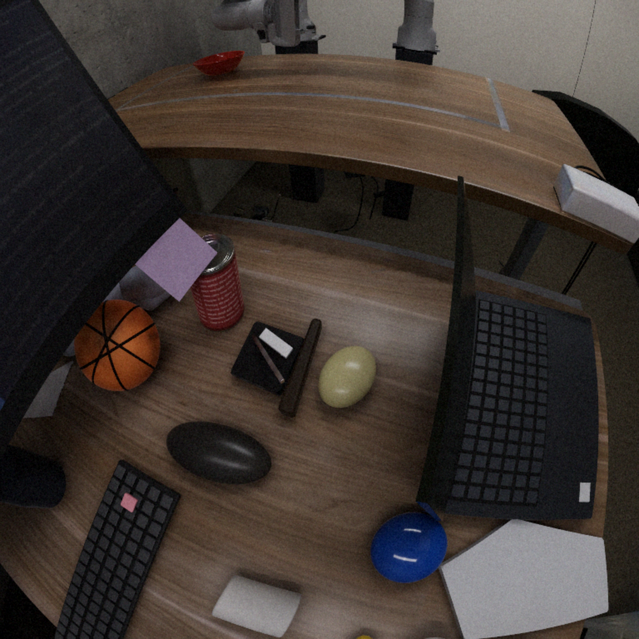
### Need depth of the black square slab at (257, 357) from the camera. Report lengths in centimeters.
39.2 cm

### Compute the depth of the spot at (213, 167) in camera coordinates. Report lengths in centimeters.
162.8 cm

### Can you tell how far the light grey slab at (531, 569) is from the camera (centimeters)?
23.3 cm

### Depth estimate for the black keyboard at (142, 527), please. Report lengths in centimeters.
28.0 cm

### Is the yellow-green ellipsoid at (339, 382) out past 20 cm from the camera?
Yes

